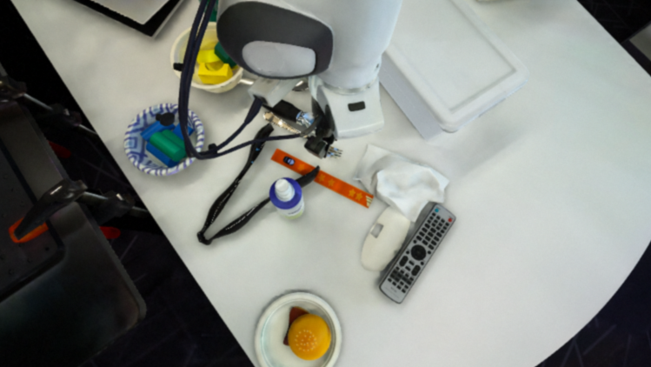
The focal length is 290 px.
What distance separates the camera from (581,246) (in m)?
0.59

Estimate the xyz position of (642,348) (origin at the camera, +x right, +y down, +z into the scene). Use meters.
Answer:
(1.370, 0.712, 1.247)

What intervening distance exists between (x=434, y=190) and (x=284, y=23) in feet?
1.49

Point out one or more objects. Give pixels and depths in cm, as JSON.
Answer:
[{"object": "orange strip", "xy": [344, 189], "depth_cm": 59.4}, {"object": "toy burger bun", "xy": [309, 331], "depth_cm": 50.3}, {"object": "crumpled paper napkin", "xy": [417, 188], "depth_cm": 59.0}]

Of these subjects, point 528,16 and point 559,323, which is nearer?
point 559,323

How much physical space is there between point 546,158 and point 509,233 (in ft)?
0.63

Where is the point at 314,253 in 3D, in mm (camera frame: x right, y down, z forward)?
(-21, 136, 567)

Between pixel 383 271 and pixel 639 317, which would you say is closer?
pixel 383 271

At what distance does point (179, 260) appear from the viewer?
4.164 feet

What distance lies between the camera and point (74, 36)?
0.66 metres

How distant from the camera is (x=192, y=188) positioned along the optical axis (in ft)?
1.93

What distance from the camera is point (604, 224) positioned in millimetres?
600

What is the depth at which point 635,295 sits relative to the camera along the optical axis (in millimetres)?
1299

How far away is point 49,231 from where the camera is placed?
407mm

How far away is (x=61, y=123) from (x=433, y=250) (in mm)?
718

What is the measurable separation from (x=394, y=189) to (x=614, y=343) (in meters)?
1.46

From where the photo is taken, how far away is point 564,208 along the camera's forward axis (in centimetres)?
60.5

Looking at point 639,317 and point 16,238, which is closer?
point 16,238
